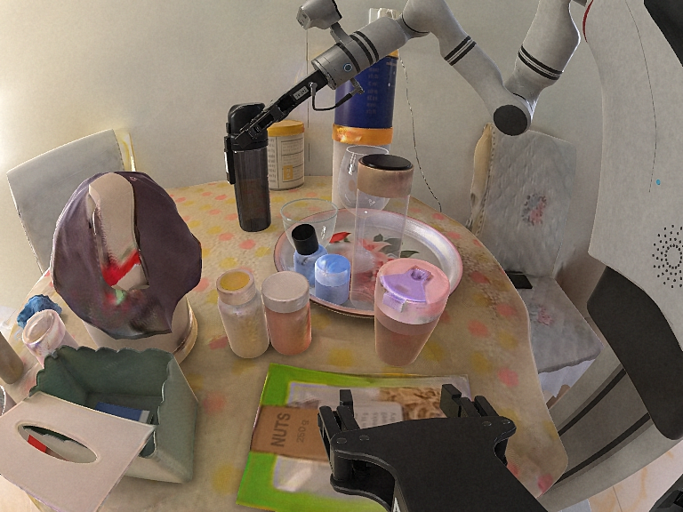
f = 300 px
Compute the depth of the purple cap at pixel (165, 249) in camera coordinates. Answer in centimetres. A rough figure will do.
26 centimetres

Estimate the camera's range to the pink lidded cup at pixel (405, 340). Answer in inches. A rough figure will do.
12 inches

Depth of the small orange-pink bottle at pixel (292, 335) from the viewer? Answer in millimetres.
326 millimetres

